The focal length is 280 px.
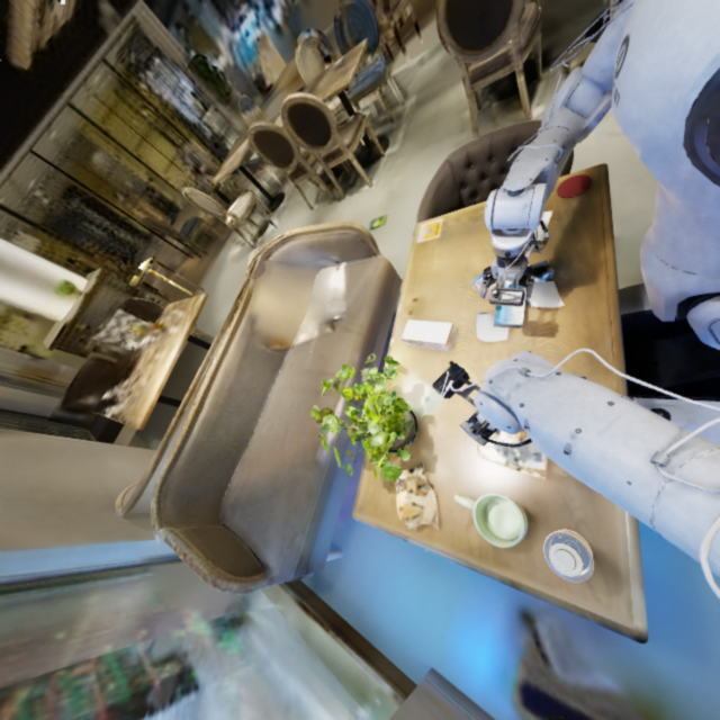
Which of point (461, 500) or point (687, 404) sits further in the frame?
point (687, 404)

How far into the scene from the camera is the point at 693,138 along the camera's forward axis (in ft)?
0.956

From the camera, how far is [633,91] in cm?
31.3

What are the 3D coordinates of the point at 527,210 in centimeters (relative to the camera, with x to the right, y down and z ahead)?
(31.8, -28.4, 53.4)

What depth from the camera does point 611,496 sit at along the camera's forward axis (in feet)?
0.796

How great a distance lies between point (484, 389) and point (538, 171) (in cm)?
44.7

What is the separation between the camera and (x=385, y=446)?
67.4cm

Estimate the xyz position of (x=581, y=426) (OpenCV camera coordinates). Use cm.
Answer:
(20.3, 6.2, 25.8)

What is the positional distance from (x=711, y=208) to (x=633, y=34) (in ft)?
0.759

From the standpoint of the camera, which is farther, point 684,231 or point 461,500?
point 461,500

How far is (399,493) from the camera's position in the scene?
769 millimetres

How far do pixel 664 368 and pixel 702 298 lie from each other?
0.580 m

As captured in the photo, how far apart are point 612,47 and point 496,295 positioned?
455 mm

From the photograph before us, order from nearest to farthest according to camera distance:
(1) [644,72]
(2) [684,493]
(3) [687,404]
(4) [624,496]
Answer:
(2) [684,493] → (4) [624,496] → (1) [644,72] → (3) [687,404]

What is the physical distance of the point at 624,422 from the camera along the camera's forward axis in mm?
239

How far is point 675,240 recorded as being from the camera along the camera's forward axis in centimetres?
45.6

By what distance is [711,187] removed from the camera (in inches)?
13.23
